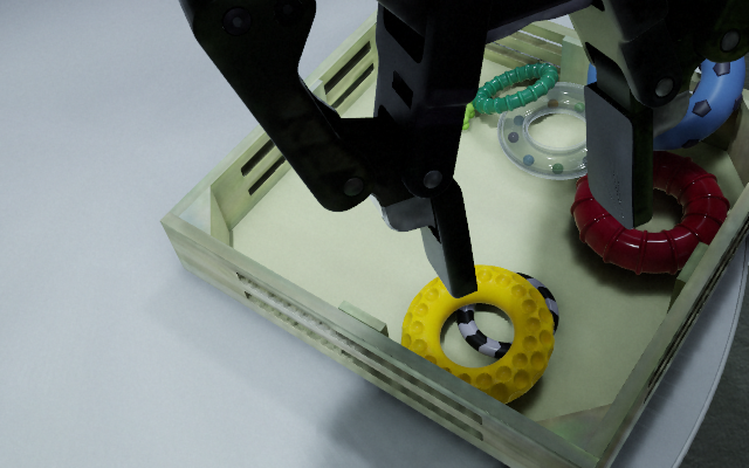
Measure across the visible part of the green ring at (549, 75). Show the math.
True size: about 6.2 cm
Opposite edges: (472, 106), (556, 72)
Apparent size = sqrt((556 - 472)^2 + (106 - 72)^2) = 91 px
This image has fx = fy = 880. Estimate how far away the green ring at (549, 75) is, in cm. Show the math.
Distance = focal length * true size / apparent size = 880 * 6.2 / 91 = 60.0 cm
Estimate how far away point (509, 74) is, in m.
0.642
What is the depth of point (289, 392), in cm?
52.5
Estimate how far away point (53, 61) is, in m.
0.741
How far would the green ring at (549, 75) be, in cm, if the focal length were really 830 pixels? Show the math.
Distance = focal length * true size / apparent size = 830 * 6.2 / 91 = 56.5 cm
